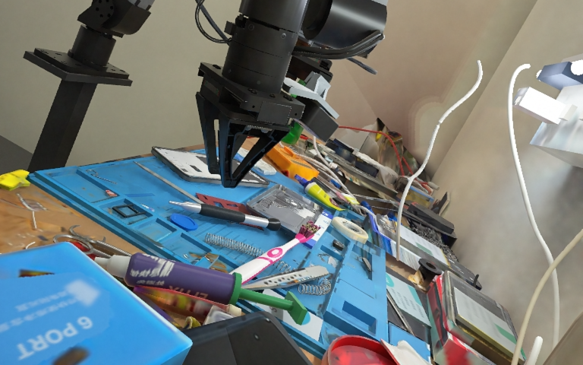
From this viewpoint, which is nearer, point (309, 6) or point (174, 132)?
point (309, 6)

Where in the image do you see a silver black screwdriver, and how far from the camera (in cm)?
[259, 221], 48.3 cm

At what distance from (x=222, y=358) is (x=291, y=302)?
10.6cm

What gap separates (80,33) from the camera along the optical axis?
0.81 metres

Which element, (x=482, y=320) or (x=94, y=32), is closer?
(x=482, y=320)

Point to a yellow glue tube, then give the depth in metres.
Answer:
(313,190), 0.734 metres

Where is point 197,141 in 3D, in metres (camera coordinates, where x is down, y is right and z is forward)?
(-0.179, -0.414, 2.065)

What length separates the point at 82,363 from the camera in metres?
0.17

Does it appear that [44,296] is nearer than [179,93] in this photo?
Yes

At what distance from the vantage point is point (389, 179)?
1180 mm

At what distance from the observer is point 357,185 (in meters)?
0.91

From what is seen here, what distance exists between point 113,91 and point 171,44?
1.149 feet

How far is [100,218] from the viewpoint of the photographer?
36.0 centimetres

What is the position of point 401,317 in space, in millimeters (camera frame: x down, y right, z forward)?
(132, 108, 457)

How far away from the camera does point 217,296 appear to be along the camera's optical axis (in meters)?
0.31

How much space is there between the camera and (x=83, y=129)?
2.16 metres

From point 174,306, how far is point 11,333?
0.417ft

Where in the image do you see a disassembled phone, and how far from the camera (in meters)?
(194, 166), 0.570 meters

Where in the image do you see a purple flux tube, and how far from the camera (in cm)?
[171, 277], 30.0 cm

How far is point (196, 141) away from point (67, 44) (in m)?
0.74

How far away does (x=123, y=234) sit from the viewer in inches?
13.94
